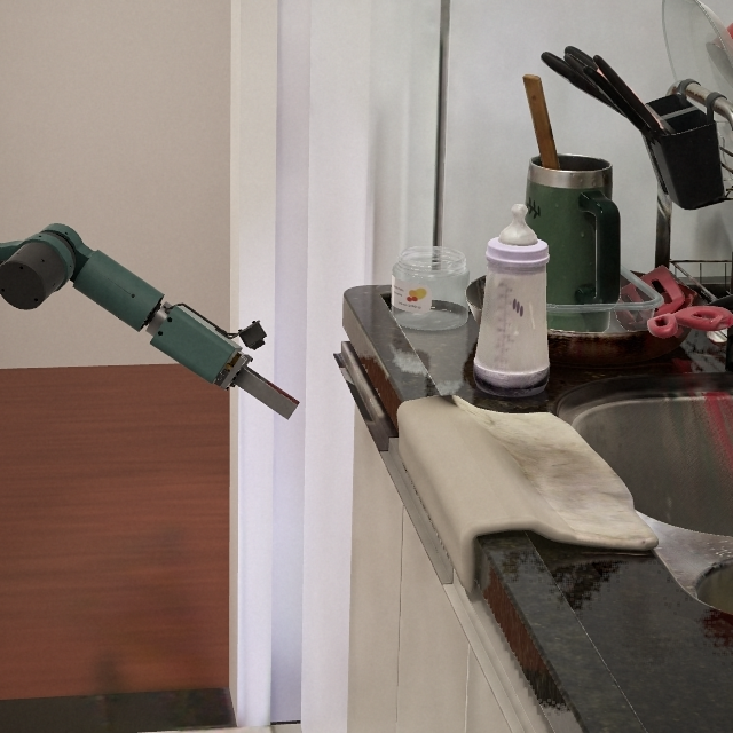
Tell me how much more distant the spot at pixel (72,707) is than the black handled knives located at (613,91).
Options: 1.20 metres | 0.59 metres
1.20 metres

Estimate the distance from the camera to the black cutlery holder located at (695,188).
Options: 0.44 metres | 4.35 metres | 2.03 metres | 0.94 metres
2.03 metres

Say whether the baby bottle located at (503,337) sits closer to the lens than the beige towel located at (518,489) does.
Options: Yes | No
No

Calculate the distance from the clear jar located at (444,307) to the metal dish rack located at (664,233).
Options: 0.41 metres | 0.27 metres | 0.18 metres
0.27 metres

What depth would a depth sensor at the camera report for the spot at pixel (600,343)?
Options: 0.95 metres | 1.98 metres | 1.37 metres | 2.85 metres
1.98 metres

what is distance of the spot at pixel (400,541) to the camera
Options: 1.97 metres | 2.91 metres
1.97 metres

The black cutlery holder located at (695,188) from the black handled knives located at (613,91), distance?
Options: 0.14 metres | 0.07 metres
0.14 metres

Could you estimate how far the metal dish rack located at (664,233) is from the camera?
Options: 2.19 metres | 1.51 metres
2.19 metres

